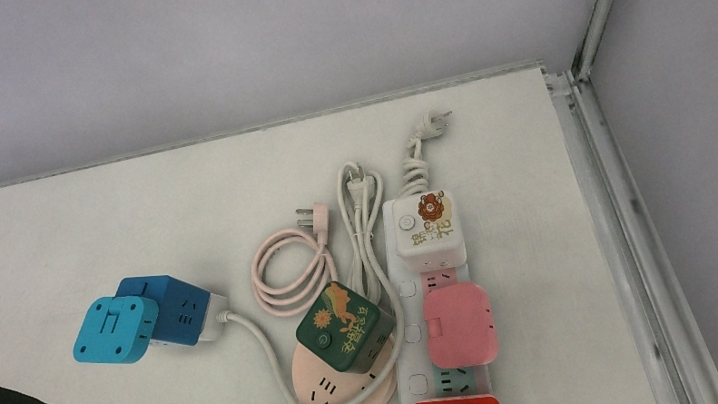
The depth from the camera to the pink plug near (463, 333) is 25.8 cm.
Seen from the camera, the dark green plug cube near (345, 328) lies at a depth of 26.3 cm.
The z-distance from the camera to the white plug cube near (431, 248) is 27.0 cm.
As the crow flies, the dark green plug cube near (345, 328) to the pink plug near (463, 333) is 9.5 cm.
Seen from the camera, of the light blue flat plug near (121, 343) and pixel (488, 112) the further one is pixel (488, 112).
